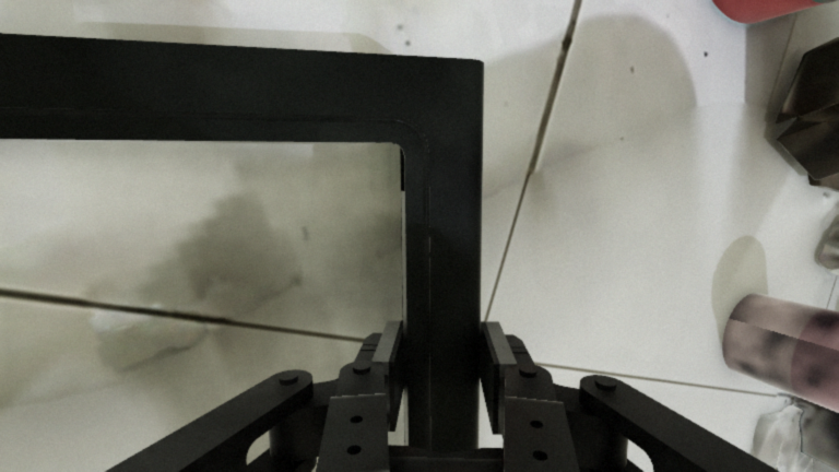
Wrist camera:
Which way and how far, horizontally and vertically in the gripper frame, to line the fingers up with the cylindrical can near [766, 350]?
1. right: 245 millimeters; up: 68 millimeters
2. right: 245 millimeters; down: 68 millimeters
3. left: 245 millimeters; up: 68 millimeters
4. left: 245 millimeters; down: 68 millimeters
2.
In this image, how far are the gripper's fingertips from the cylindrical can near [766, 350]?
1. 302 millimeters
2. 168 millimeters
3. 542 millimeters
1.
